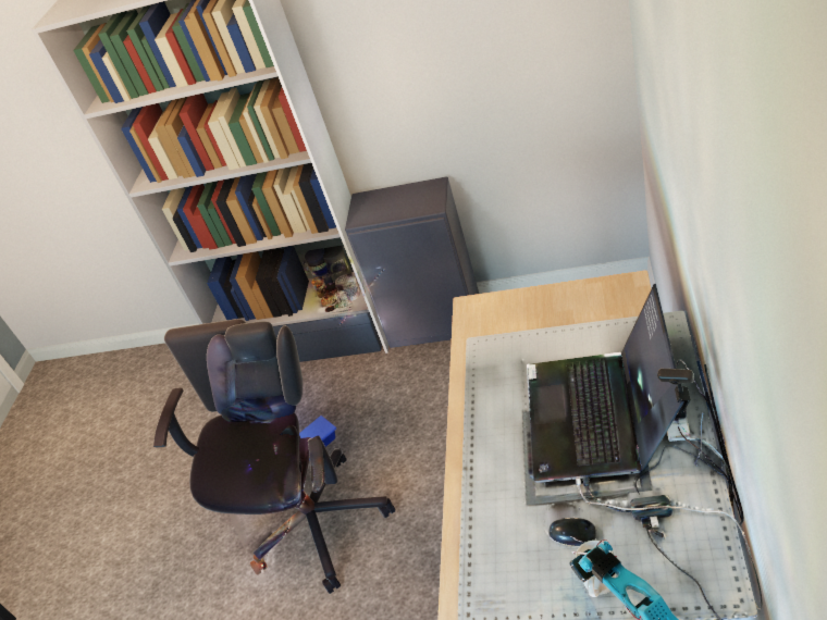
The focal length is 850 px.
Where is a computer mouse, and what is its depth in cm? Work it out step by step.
Pixel: (576, 534)
Opposite edges: (548, 532), (596, 532)
Apparent size = 596 - 548 = 48 px
True size ≈ 10.9 cm
Depth = focal length · true size / apparent size = 850 · 10.9 / 48 = 193.0 cm
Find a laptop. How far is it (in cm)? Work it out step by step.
Pixel: (632, 405)
Opposite edges: (532, 451), (674, 360)
Apparent size = √((674 - 532)² + (451 - 360)²) = 169 px
True size ≈ 43.6 cm
Depth = focal length · true size / apparent size = 850 · 43.6 / 169 = 219.3 cm
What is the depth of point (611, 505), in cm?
201.7
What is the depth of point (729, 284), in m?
1.672
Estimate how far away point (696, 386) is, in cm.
221.2
